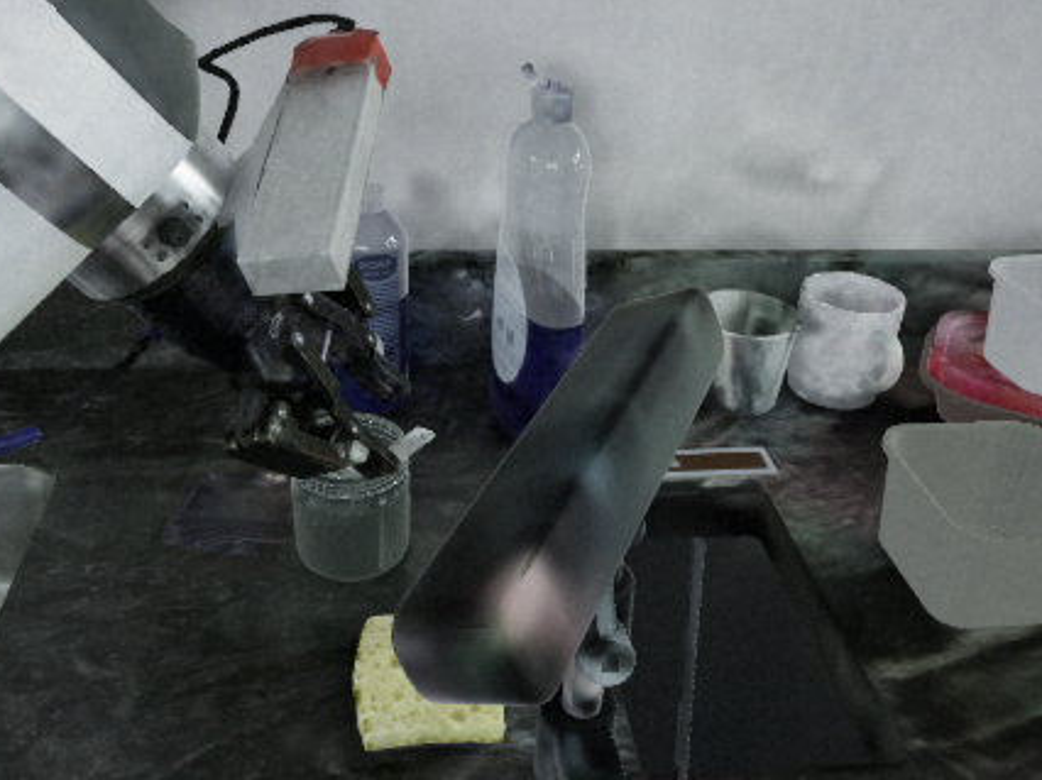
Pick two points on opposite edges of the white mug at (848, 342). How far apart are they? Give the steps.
Real size: about 11.8 cm
Endpoints: (836, 408), (861, 274)
Apparent size = sqrt((861 - 836)^2 + (408 - 274)^2) = 136 px
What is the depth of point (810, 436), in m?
0.814
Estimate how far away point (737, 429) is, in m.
0.820
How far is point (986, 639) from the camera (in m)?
0.626
